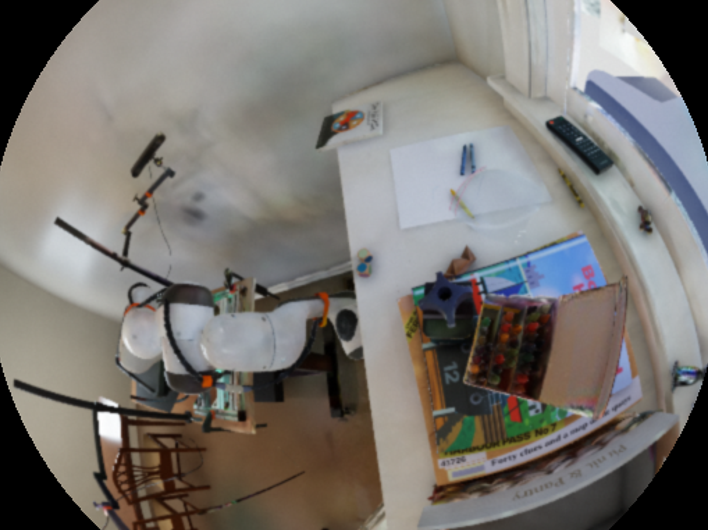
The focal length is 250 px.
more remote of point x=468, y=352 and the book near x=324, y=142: the book near x=324, y=142
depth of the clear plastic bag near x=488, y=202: 311 millimetres
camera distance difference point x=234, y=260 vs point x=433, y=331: 1305 millimetres
